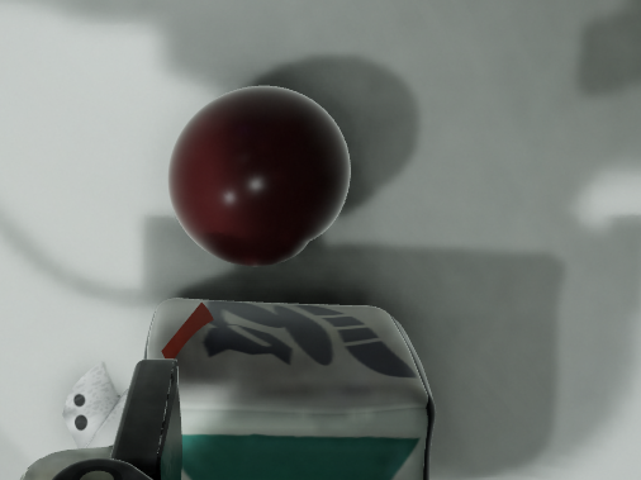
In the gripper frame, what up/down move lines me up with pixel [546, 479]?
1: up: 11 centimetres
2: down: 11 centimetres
2
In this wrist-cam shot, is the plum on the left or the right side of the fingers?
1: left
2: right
1
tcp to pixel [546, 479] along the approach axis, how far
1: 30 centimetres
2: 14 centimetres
2
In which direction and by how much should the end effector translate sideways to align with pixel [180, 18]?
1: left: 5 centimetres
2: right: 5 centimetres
1
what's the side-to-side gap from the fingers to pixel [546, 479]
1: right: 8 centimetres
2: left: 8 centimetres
1
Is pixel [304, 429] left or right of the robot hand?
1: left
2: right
1
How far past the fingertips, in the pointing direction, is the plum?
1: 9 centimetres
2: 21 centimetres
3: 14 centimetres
1
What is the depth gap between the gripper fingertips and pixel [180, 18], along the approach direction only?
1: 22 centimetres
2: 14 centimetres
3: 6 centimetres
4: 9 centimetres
2
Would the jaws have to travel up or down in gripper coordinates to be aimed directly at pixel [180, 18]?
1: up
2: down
1
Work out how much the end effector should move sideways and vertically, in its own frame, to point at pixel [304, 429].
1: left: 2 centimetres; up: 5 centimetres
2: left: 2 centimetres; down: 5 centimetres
2
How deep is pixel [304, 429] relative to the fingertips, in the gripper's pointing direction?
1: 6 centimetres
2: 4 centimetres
1
